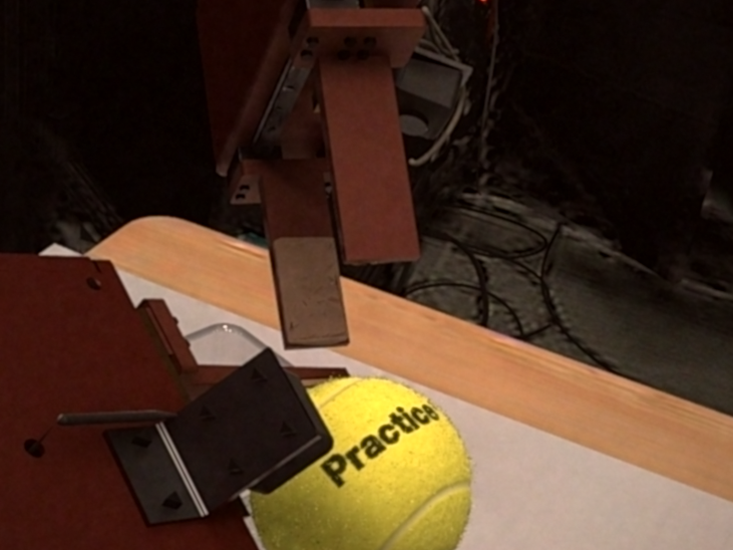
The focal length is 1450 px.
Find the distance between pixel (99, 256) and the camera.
85cm
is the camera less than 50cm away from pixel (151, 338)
Yes
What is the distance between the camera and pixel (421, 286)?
222cm
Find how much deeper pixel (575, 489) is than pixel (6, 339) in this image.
33cm
